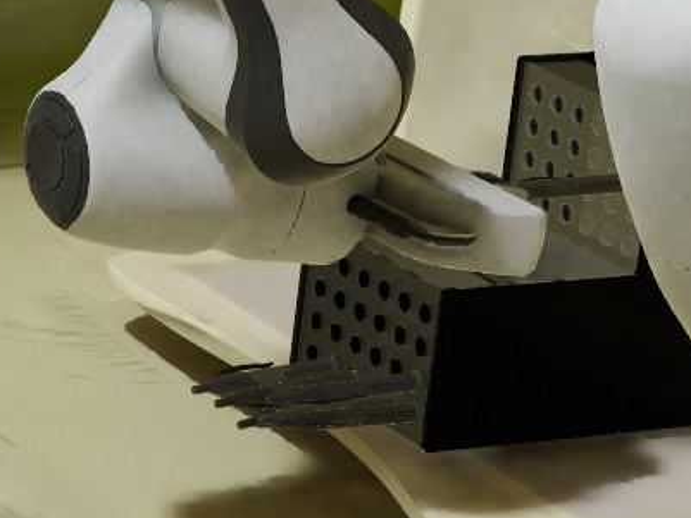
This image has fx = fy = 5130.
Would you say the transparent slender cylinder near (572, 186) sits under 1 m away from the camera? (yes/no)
No.

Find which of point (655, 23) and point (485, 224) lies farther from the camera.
Point (485, 224).

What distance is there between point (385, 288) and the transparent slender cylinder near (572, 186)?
Approx. 0.12 m.

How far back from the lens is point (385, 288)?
Approx. 2.81 m.

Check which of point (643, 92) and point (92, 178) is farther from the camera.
Point (92, 178).

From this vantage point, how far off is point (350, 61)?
Approx. 2.51 m.

